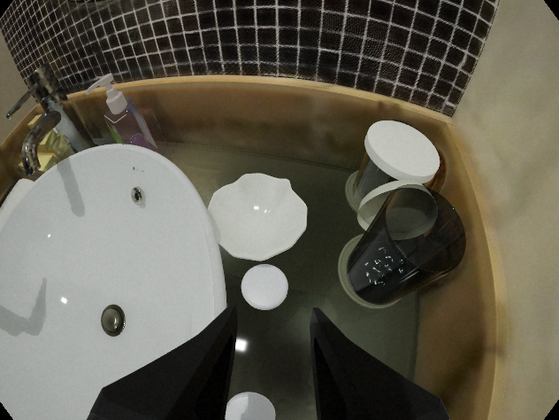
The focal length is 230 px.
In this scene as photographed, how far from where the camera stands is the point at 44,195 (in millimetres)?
249

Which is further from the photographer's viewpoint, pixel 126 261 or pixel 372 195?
pixel 126 261

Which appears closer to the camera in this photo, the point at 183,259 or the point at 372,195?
the point at 372,195

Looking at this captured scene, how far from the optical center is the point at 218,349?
7.0 centimetres

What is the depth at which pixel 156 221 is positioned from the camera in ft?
0.92

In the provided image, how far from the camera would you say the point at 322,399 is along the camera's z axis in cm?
7.2

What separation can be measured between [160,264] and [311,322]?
0.25 meters

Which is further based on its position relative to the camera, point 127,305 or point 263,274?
point 127,305

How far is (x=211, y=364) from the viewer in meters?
0.06

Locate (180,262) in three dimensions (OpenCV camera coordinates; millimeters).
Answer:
(-116, 62, 253)

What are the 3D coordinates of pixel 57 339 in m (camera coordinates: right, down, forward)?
(-0.354, 0.207, 0.208)

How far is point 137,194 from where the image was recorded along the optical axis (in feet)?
0.91

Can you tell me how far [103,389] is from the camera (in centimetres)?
3.1

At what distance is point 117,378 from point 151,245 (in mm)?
205

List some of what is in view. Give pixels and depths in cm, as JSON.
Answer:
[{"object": "chrome tap", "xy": [61, 117], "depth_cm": 23.3}, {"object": "soap pump bottle", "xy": [120, 126], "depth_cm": 23.9}, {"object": "coaster", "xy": [341, 263], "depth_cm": 22.6}, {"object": "white scalloped dish", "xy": [279, 214], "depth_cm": 24.6}, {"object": "dark glass tumbler", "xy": [393, 247], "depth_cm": 13.0}]

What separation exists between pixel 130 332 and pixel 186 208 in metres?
0.22

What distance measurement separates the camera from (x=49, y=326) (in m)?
0.21

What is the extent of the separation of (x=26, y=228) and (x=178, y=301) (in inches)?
12.73
